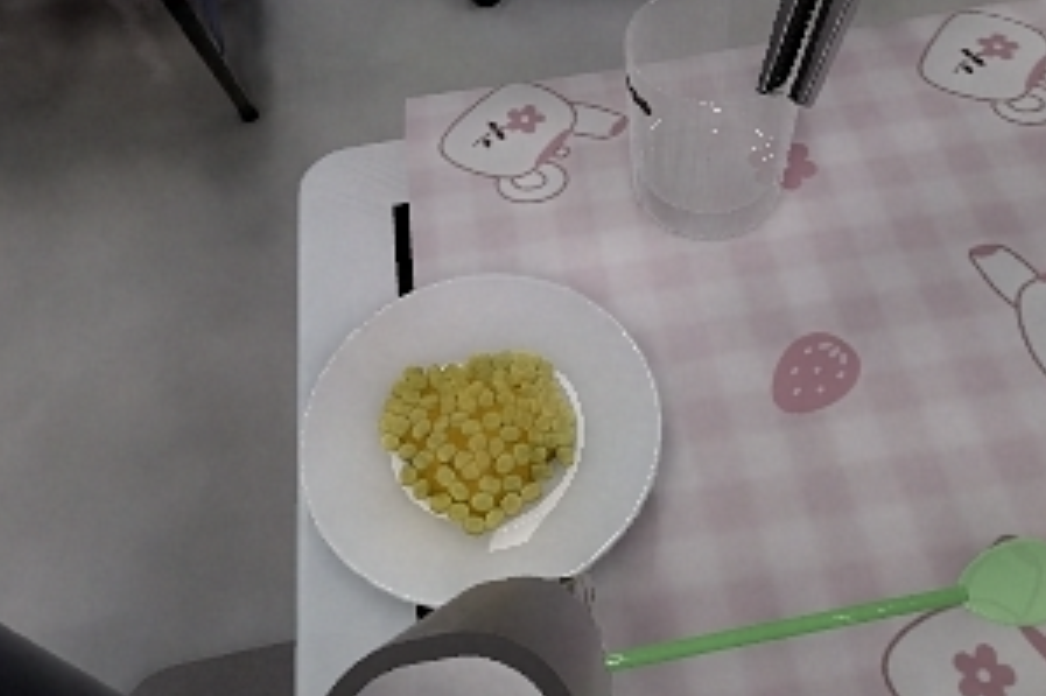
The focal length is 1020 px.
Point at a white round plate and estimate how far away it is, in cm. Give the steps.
Position in the image: (585, 375)
Edge pixels: (301, 477), (657, 392)
Span in the image = sqrt((657 - 301)**2 + (477 - 392)**2) = 366 px
Physical span ~ 15.5 cm
Distance from the camera = focal length * physical span / span in the image = 1020 * 15.5 / 366 = 43.2 cm
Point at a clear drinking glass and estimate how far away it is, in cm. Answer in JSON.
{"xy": [725, 141], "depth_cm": 44.0}
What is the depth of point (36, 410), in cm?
138.9
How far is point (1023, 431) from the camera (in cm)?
43.0
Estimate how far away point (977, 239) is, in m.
0.49
